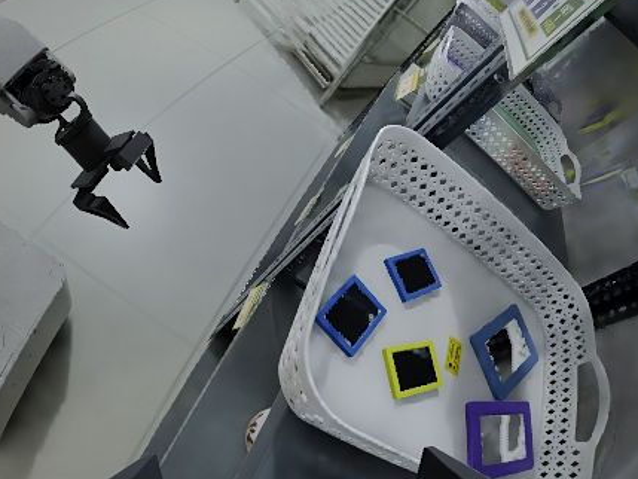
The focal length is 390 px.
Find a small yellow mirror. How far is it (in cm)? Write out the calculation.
Position in the image: (402, 365)
Endpoints: (406, 343), (418, 392)
Span in pixels = sqrt((418 - 406)^2 + (392 - 343)^2) = 50 px
Real span ≈ 4.0 cm
Depth = focal length * real span / span in pixels = 390 * 4.0 / 50 = 31.2 cm
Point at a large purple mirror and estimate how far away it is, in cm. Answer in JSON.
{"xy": [494, 433], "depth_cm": 31.6}
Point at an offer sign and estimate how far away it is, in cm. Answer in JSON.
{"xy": [530, 31], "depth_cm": 24.1}
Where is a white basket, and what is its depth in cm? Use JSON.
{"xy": [384, 225], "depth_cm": 35.1}
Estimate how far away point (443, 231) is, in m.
0.385
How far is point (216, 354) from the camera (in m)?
1.034
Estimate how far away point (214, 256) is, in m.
1.222
